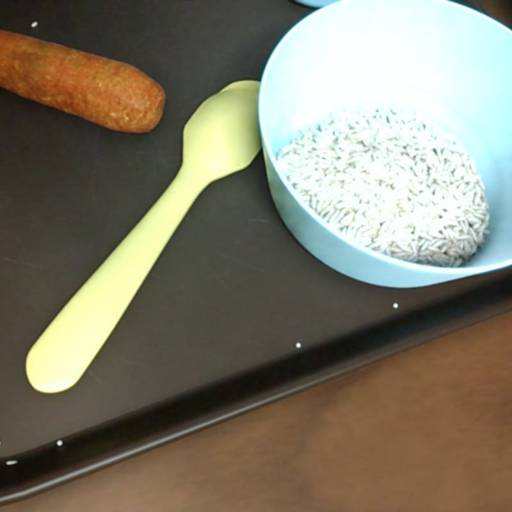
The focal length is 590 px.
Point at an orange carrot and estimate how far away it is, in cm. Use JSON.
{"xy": [64, 79], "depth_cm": 23.5}
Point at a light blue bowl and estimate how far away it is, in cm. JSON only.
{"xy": [456, 54], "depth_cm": 24.5}
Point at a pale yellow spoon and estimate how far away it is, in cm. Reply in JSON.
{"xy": [75, 336], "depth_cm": 21.4}
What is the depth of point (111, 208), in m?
0.241
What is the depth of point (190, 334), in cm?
22.2
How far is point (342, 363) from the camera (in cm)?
20.6
